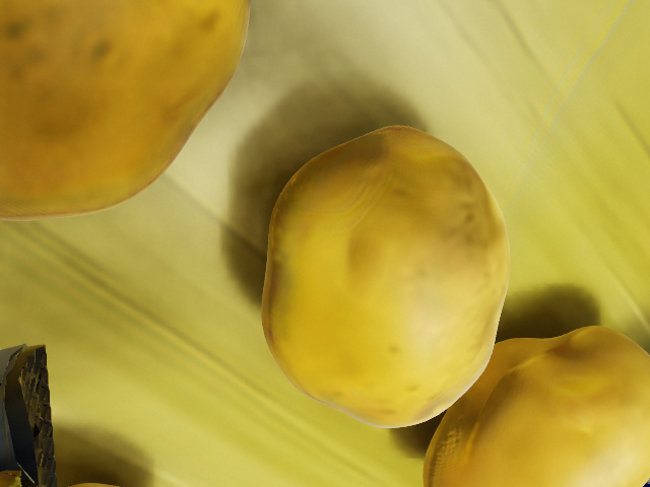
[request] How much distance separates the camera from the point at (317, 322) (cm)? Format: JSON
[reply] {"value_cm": 18.4}
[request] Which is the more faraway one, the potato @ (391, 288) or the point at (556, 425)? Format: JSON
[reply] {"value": "point at (556, 425)"}
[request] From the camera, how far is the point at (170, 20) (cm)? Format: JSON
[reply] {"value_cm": 12.7}
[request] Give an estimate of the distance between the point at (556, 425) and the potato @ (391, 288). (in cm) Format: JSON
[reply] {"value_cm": 9.5}
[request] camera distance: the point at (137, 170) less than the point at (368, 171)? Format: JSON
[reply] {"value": true}
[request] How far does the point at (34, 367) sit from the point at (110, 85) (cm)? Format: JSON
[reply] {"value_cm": 5.0}
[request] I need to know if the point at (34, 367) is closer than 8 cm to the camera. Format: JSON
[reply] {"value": false}
